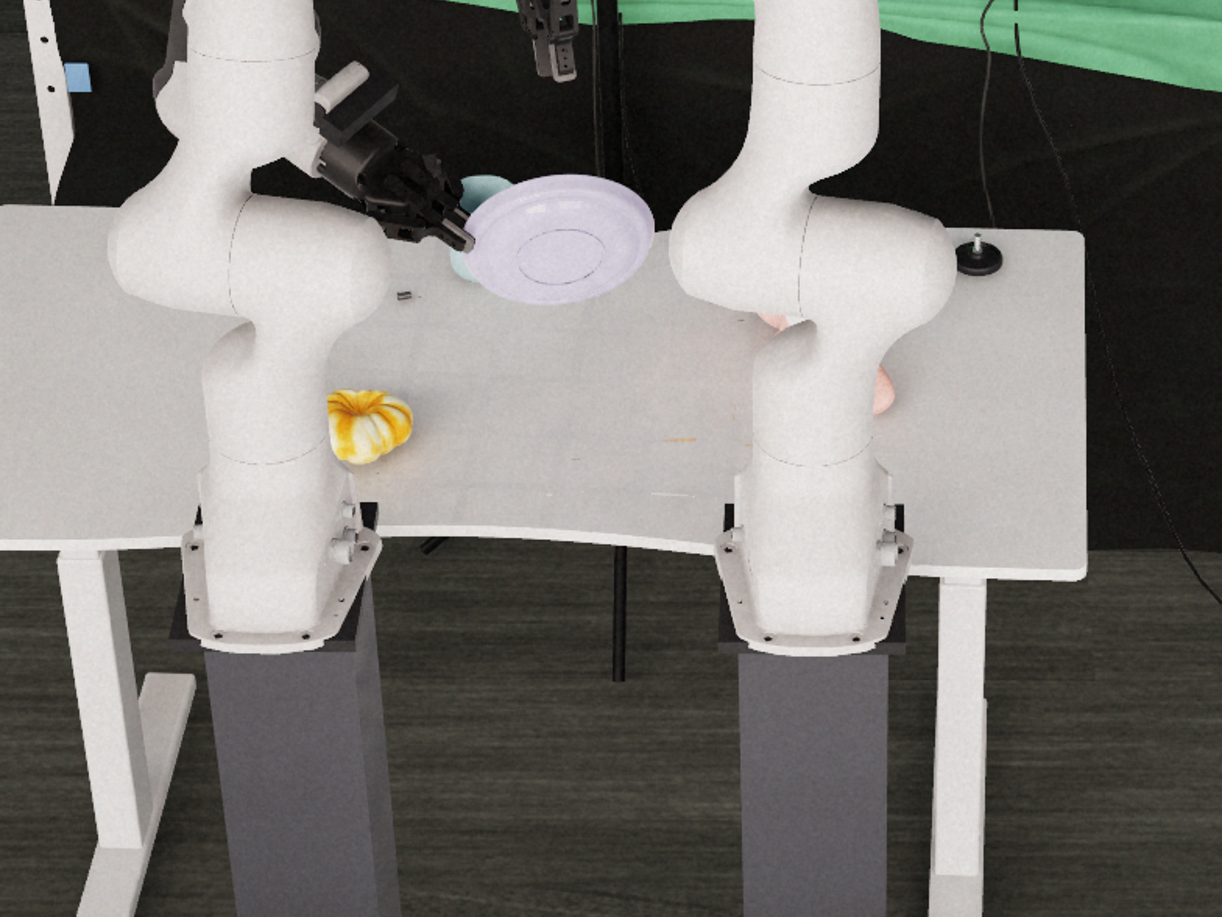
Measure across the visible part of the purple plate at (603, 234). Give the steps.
Physical size ~ 17.8 cm
Edges: (475, 240), (653, 240)
Apparent size = 653 - 475 = 178 px
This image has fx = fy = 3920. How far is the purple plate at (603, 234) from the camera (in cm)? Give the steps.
Depth = focal length * physical size / apparent size = 3920 * 17.8 / 178 = 392.0 cm
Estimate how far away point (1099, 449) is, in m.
4.847
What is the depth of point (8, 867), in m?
4.511
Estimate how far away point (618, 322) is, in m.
4.184
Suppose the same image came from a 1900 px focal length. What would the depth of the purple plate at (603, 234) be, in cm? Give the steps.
Depth = focal length * physical size / apparent size = 1900 * 17.8 / 178 = 190.0 cm
